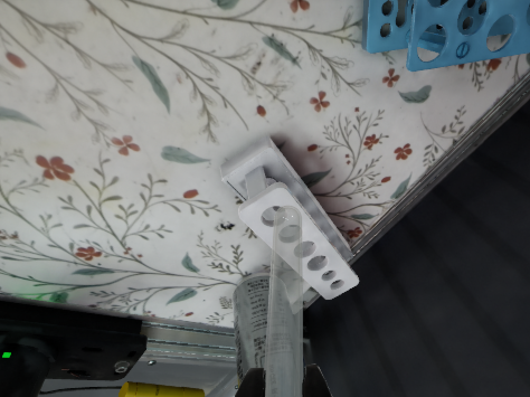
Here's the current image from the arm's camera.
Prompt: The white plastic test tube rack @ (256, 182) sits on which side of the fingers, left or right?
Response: left

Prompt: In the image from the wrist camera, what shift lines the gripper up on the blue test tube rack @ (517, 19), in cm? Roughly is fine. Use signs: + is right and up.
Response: [+12, +12]

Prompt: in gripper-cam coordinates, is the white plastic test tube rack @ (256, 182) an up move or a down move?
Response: up

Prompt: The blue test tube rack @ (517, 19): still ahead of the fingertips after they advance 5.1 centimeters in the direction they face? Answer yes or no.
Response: Yes

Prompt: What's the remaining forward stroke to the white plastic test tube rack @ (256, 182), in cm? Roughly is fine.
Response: 12

